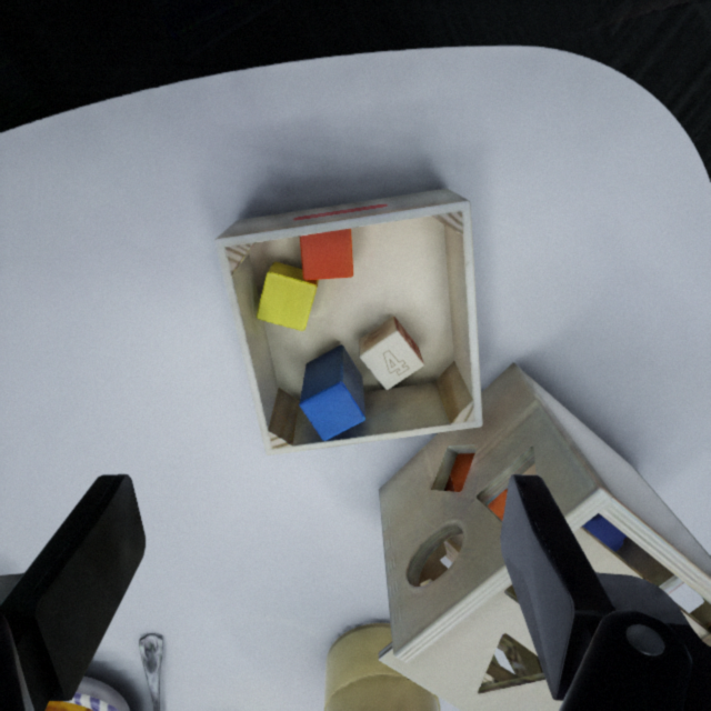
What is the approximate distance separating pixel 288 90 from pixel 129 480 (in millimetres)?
257

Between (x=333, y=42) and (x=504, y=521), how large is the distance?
102.2 cm

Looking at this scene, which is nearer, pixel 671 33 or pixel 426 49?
pixel 426 49

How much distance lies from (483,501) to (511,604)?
0.055m

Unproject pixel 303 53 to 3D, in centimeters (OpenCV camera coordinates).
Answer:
(-9.2, -53.7, 95.8)

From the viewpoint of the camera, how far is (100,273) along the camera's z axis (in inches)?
13.44

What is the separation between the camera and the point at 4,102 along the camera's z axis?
88.0 cm

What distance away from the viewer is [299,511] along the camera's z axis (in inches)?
16.38

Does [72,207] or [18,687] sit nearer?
[18,687]

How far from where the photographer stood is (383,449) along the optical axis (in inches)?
15.57

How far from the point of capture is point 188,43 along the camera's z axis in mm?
851

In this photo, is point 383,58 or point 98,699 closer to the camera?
point 383,58

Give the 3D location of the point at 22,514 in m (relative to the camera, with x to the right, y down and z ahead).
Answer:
(-0.255, 0.122, 0.413)

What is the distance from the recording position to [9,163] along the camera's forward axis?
315 mm

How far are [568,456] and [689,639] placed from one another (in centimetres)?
19.6

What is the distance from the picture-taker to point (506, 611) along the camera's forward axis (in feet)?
0.927

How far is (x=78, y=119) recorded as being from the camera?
1.006 ft
